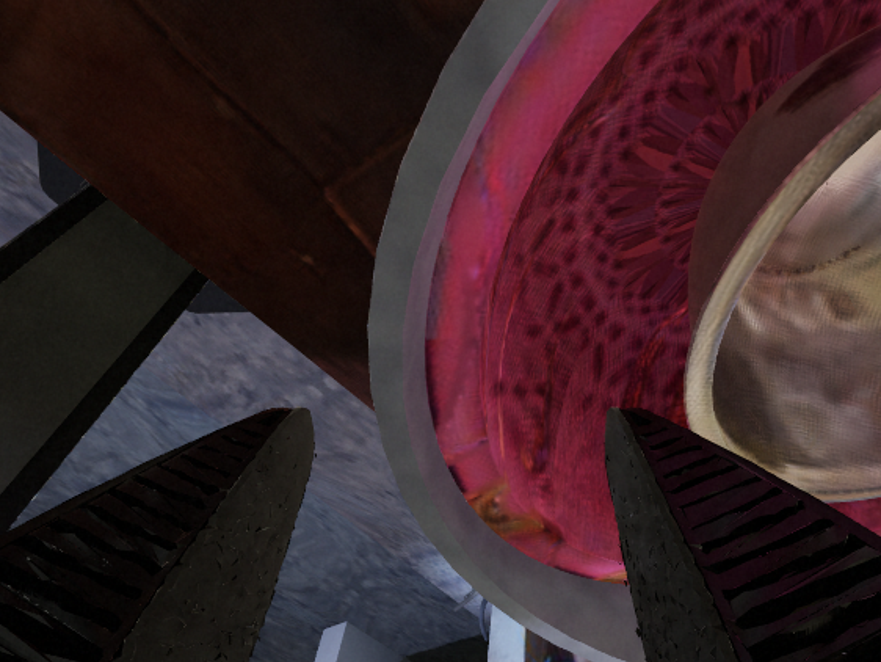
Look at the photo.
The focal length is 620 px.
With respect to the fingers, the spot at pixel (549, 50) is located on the right.
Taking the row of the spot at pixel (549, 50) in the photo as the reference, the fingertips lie below it.
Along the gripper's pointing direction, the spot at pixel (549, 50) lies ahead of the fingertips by 3.6 cm.
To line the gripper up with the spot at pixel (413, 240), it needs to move 1.1 cm left.
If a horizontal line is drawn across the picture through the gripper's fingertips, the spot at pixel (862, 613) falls below it.
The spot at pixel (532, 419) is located 12.0 cm from the end effector's fingertips.
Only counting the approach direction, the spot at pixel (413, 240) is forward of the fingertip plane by 3.6 cm.
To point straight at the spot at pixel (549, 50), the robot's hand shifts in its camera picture up.
